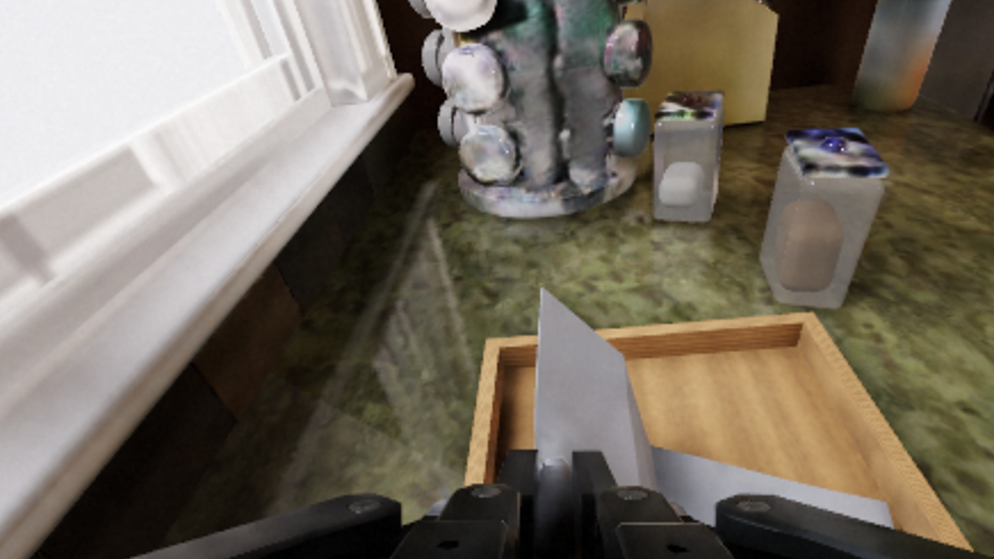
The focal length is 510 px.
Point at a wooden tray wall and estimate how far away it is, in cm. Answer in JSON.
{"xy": [901, 468], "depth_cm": 19.7}
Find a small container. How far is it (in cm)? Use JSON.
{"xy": [675, 195], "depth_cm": 40.0}
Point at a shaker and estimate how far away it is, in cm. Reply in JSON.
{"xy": [812, 249], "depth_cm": 28.9}
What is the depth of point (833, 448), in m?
0.23
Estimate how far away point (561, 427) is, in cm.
16.2
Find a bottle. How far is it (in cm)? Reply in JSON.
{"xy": [913, 21], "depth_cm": 50.0}
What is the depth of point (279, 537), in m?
0.07
